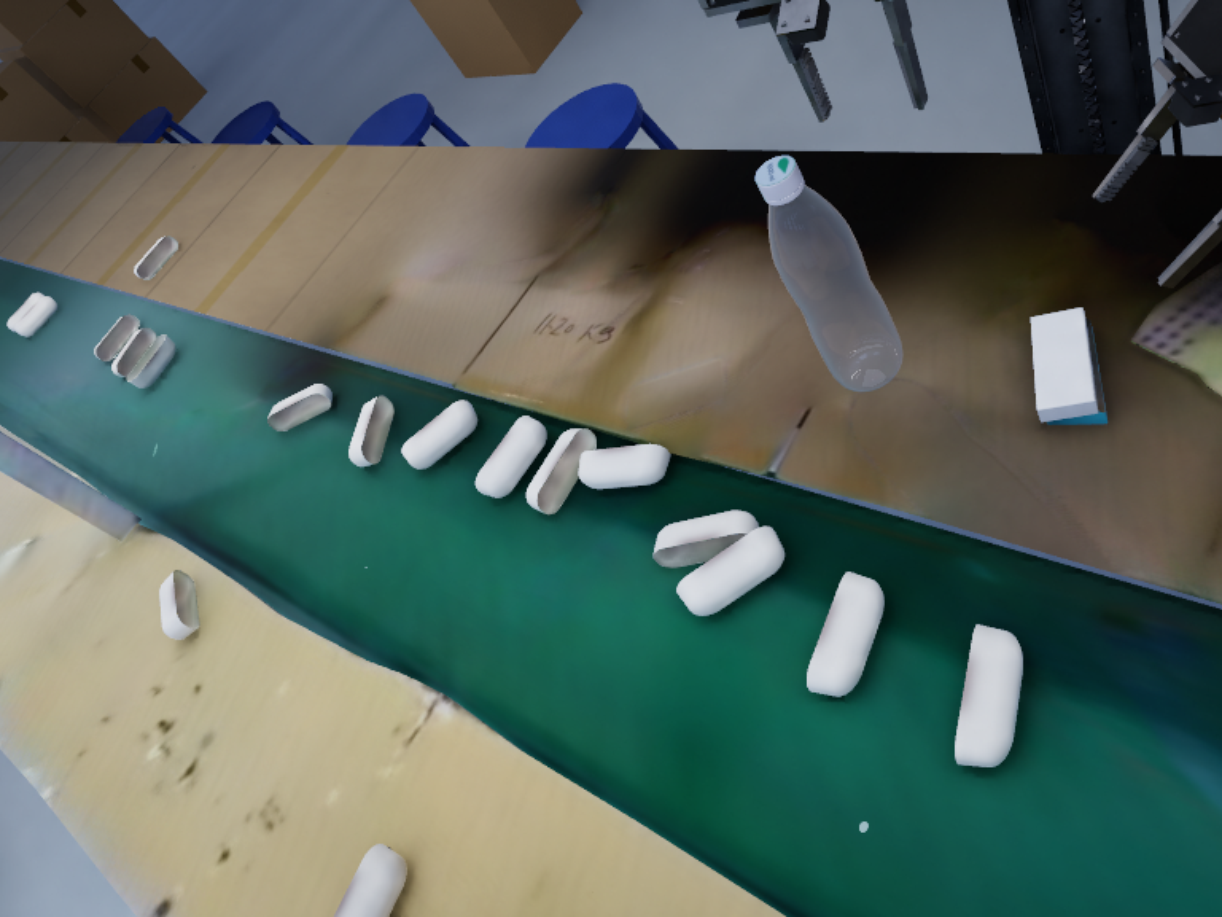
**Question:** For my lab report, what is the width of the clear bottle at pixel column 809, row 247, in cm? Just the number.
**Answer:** 6.9

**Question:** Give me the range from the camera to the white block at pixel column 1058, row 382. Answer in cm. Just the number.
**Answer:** 82.4

